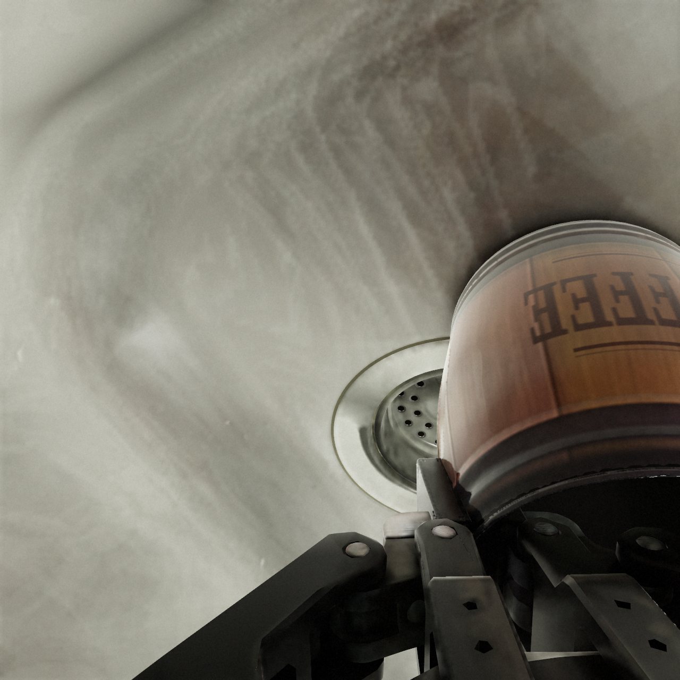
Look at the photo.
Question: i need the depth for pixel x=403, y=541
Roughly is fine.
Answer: About 13 centimeters

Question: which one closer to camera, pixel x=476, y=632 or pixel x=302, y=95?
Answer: Pixel x=476, y=632

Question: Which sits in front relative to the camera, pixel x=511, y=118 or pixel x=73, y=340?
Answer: Pixel x=511, y=118

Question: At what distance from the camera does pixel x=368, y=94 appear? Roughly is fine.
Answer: About 18 centimeters

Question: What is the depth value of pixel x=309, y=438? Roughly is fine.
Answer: About 27 centimeters

